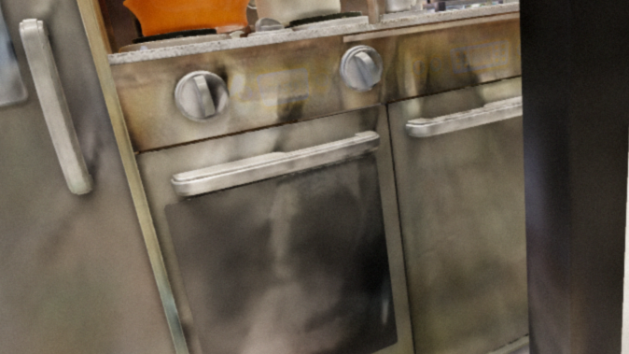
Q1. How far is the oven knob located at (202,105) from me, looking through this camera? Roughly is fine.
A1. Estimated at 0.48 meters.

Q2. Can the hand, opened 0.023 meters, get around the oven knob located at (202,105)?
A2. no

